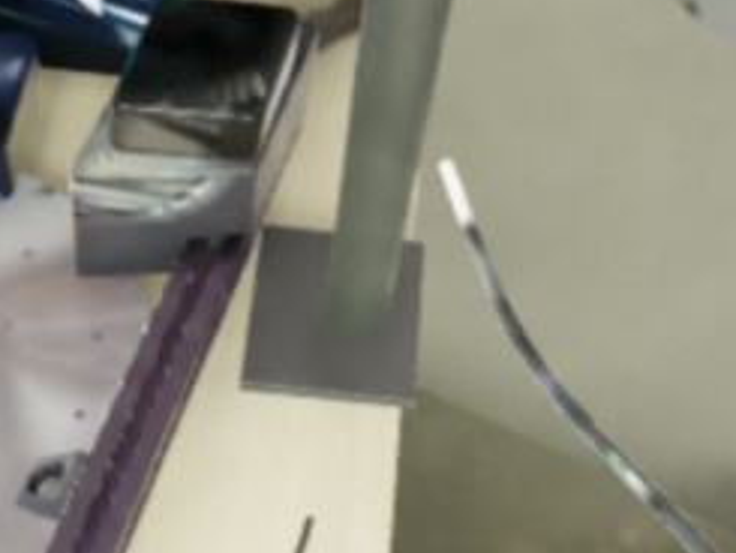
Prompt: the depth at the grey rectangular box at (109, 187)? Roughly is fine.
Response: The depth of the grey rectangular box at (109, 187) is 55 centimeters.

Prompt: depth of point (160, 241)
Roughly is fine.
Response: From the viewpoint of this photo, point (160, 241) is 59 centimeters away.

Prompt: From this vantage point, how far off is point (277, 259)? Roughly is fine.
Response: In camera coordinates, point (277, 259) has a depth of 62 centimeters.

Prompt: Which of point (19, 55) and point (142, 124) is the camera farther from?
Response: When point (19, 55) and point (142, 124) are compared by camera distance, the farther is point (19, 55).

Prompt: Calculate the distance from point (292, 371) to the grey rectangular box at (109, 187). Roughly is fine.
Response: In the real scene, point (292, 371) and the grey rectangular box at (109, 187) are separated by 12 centimeters, point to point.

